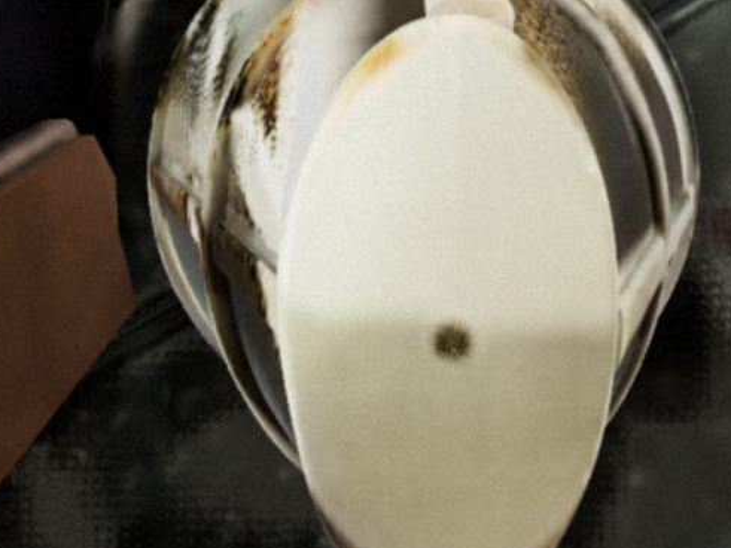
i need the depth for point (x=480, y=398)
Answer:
74 mm
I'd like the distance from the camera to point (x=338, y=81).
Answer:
76 mm
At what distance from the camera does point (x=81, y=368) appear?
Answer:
84 mm
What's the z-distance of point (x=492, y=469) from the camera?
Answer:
76 mm
